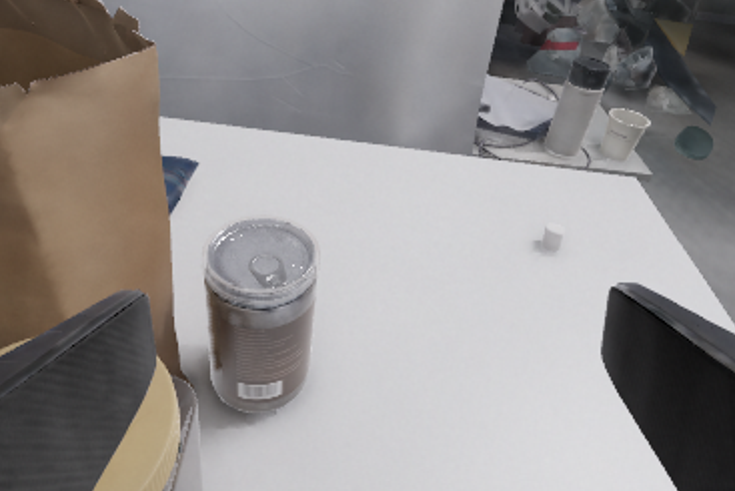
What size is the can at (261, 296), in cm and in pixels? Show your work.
Physical size ≈ 13.5 cm
Endpoints: (261, 214), (261, 412)
Apparent size = 412 - 214 = 198 px
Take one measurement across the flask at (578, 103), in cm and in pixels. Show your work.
Physical size ≈ 18.7 cm
Endpoints: (559, 154), (595, 58)
Apparent size = sqrt((595 - 559)^2 + (154 - 58)^2) = 103 px
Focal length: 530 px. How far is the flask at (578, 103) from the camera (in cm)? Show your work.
Distance = focal length * physical size / apparent size = 530 * 18.7 / 103 = 96.2 cm
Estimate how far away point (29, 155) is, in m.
0.195
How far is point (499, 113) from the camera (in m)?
1.063
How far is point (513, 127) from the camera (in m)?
1.039
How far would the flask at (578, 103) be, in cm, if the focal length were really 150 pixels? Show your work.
Distance = focal length * physical size / apparent size = 150 * 18.7 / 103 = 27.2 cm
